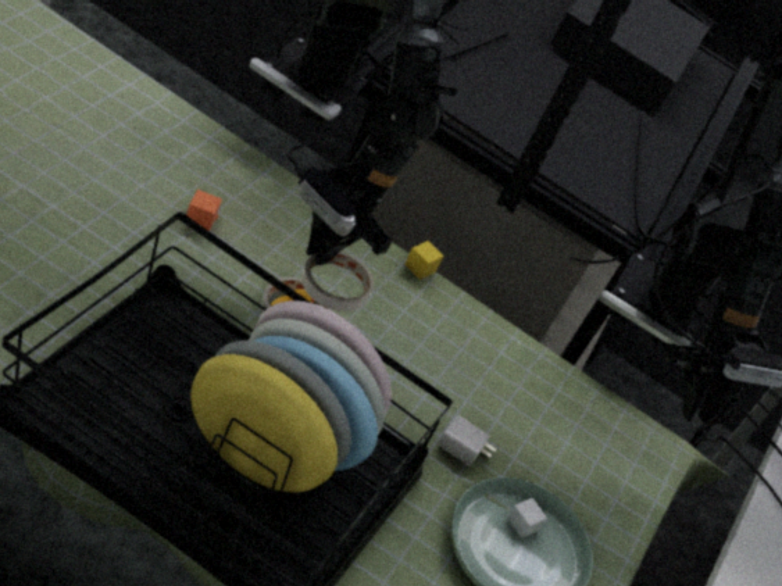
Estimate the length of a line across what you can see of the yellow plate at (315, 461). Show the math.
Actual size ~ 17.7 cm
Opposite edges: (195, 376), (335, 465)
Size in pixels = sqrt((335 - 195)**2 + (465 - 376)**2) = 166 px
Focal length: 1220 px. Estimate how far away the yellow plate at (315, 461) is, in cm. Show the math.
Depth = focal length * actual size / size in pixels = 1220 * 17.7 / 166 = 130.1 cm
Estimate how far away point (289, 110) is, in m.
2.926
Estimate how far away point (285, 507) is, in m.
1.379
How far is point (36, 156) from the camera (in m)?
1.599
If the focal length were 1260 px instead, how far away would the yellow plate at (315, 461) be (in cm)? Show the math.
Depth = focal length * actual size / size in pixels = 1260 * 17.7 / 166 = 134.3 cm
